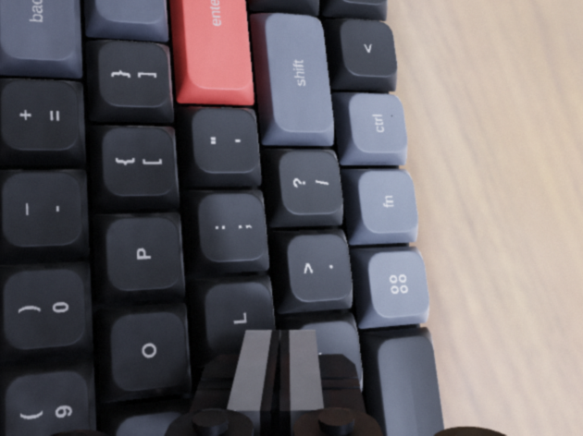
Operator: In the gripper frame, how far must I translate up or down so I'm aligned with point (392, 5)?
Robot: Up: 0.077 m.
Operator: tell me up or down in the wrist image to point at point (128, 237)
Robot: Up.
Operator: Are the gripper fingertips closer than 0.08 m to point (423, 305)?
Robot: Yep.
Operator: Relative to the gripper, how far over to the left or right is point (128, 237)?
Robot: Left: 0.031 m.
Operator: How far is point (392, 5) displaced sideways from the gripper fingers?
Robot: Right: 0.030 m.
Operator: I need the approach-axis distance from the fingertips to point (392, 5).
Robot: 0.084 m.
